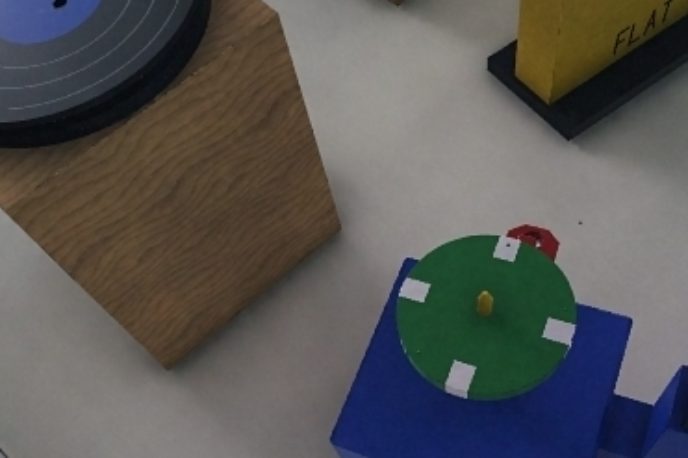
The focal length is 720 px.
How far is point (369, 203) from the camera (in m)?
0.51
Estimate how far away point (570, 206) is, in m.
0.49
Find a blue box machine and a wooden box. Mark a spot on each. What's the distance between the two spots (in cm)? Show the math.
Blue box machine: pixel (460, 419), depth ≈ 31.1 cm
Wooden box: pixel (180, 210), depth ≈ 38.1 cm
Gap across the image ≈ 17.3 cm
Depth gap = 38.1 - 31.1 = 7.0 cm
Total distance = sqrt(gap across the image^2 + depth gap^2) = sqrt(17.3^2 + 7.0^2) = 18.7 cm
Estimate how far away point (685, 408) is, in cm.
25.8
